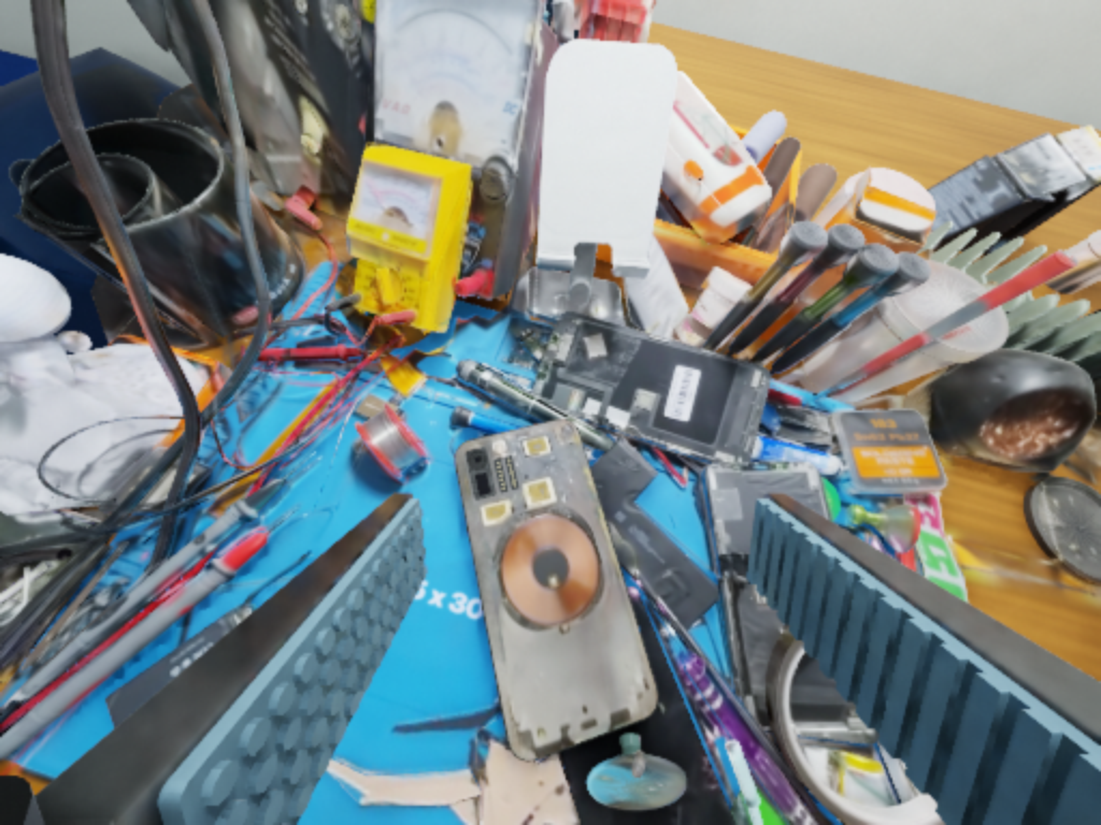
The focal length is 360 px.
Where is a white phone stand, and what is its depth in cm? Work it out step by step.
Location: (596, 194)
Endpoints: (539, 178), (659, 189)
Size in the image = sqrt((659 - 539)**2 + (189 - 178)**2) = 121 px
True size ~ 5.8 cm
Distance from the camera = focal length * true size / size in the image = 360 * 5.8 / 121 = 17.3 cm
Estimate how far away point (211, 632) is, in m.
0.175
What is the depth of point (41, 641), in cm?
17.1
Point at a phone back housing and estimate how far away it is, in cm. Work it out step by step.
Location: (534, 566)
Endpoints: (482, 604), (621, 571)
Size in the image = sqrt((621 - 482)**2 + (604 - 571)**2) = 143 px
True size ~ 7.2 cm
Distance from the camera = focal length * true size / size in the image = 360 * 7.2 / 143 = 18.1 cm
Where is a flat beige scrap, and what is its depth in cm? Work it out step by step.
Location: (450, 785)
Endpoints: (337, 781), (481, 792)
Size in the image = sqrt((481 - 337)**2 + (792 - 781)**2) = 144 px
True size ~ 6.3 cm
Distance from the camera = focal length * true size / size in the image = 360 * 6.3 / 144 = 15.8 cm
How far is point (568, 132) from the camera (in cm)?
16.7
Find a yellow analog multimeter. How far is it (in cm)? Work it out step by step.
Location: (424, 196)
Endpoints: (385, 324), (427, 154)
Size in the image = sqrt((427 - 385)**2 + (324 - 154)**2) = 175 px
True size ~ 9.2 cm
Distance from the camera = focal length * true size / size in the image = 360 * 9.2 / 175 = 18.9 cm
